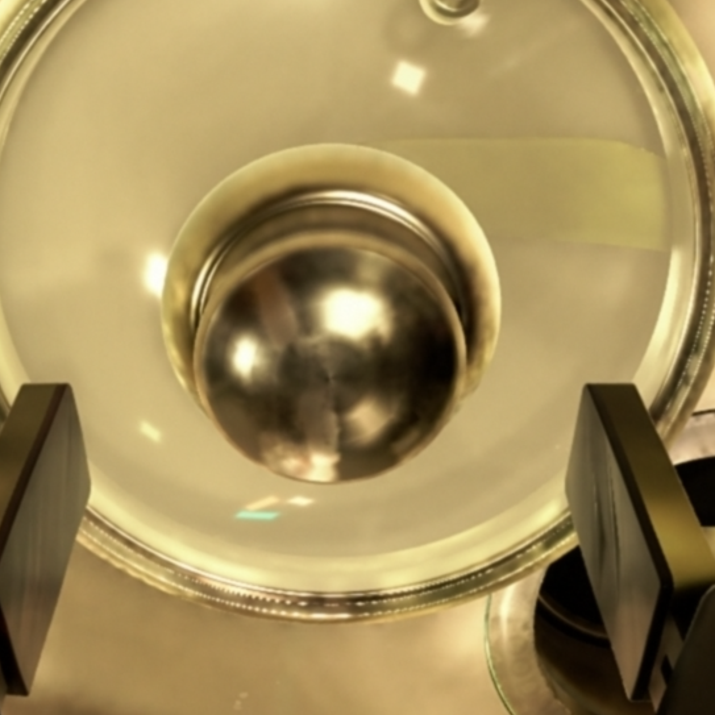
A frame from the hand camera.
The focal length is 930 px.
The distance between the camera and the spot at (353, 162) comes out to 5.9 inches.
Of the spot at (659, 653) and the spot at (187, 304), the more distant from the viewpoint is the spot at (187, 304).
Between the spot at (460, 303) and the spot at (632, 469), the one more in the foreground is the spot at (632, 469).
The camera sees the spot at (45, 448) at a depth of 4.7 inches.
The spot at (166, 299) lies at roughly 6.3 inches from the camera.
